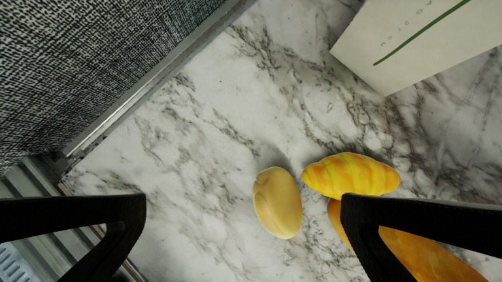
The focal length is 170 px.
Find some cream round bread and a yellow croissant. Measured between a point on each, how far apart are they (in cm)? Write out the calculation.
Cream round bread: at (281, 196), depth ≈ 19.5 cm
Yellow croissant: at (335, 168), depth ≈ 21.5 cm
Difference in the image plane ≈ 7.6 cm
Depth difference = 21.5 - 19.5 = 2.0 cm
Total distance = √(difference in the image plane² + depth difference²) = √(7.6² + 2.0²) = 7.9 cm
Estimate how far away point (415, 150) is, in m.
0.26
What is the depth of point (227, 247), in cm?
24.2
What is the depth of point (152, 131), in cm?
26.1
